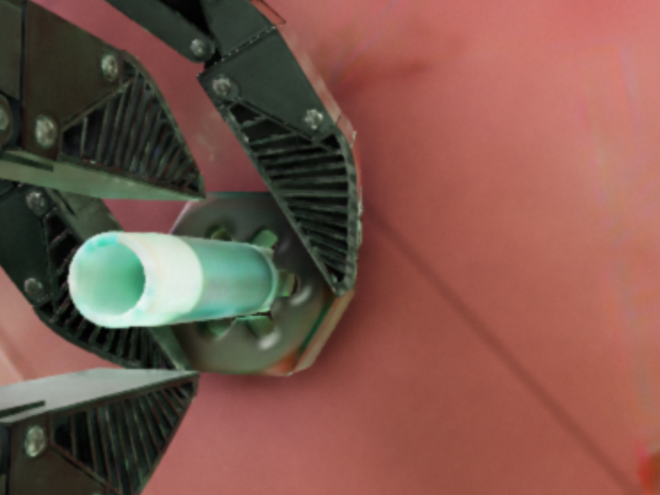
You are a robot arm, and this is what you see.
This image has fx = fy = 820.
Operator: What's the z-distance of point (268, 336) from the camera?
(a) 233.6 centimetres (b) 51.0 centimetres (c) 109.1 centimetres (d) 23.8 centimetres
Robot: d
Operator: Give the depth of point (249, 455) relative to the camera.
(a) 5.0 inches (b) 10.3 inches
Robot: b
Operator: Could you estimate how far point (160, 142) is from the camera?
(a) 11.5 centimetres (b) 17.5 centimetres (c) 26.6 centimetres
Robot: b
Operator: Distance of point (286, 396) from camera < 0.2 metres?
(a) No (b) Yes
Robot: a
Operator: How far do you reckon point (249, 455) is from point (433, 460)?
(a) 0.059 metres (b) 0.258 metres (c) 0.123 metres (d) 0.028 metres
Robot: a
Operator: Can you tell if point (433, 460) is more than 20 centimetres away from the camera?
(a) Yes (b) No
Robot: a
